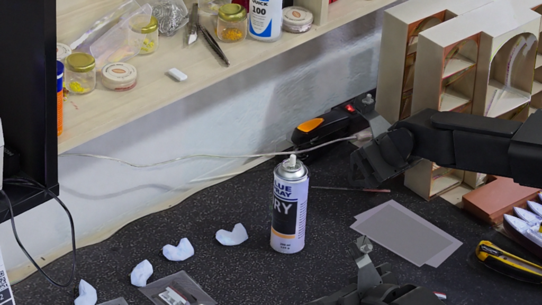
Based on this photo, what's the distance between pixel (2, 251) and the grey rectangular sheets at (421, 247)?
0.66 metres
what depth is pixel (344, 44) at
3.55 metres
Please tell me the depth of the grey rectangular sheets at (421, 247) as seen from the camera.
3.26 metres
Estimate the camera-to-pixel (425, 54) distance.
3.25 metres
